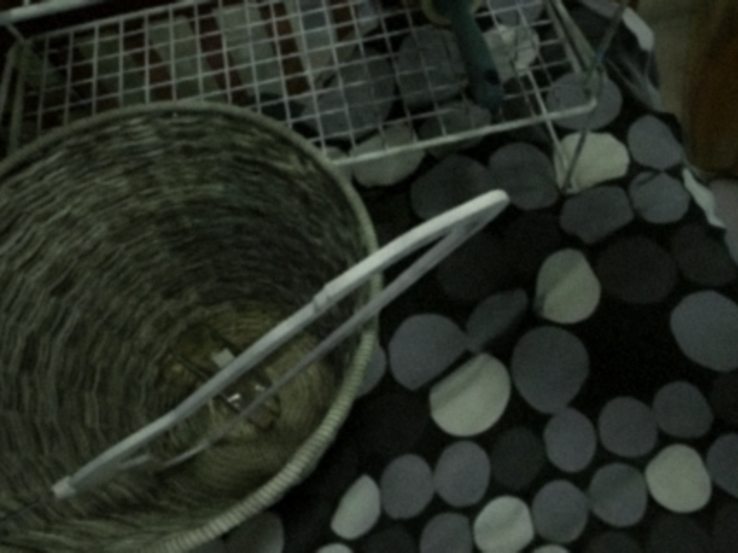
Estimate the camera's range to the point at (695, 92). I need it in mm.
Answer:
1507 mm
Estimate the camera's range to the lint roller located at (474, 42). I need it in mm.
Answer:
460 mm
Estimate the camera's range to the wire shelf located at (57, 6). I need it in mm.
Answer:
308 mm
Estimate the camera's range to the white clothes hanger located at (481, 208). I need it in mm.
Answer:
176 mm
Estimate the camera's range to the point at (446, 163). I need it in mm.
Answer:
628 mm
